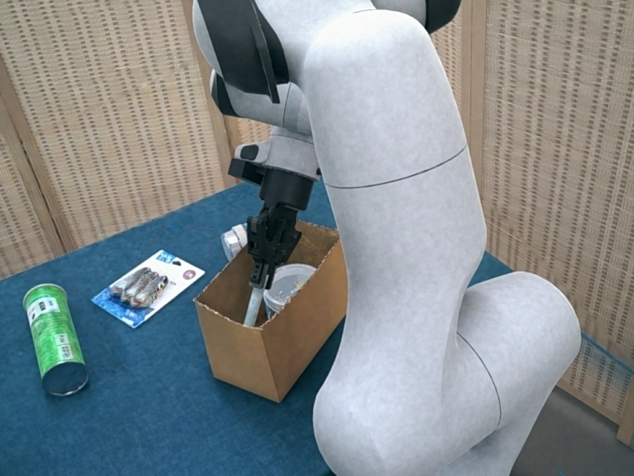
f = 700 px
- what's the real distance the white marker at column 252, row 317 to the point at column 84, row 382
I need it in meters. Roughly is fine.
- About 0.28 m
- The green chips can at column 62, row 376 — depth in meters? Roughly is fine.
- About 1.05 m
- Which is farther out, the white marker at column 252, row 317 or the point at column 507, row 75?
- The point at column 507, row 75
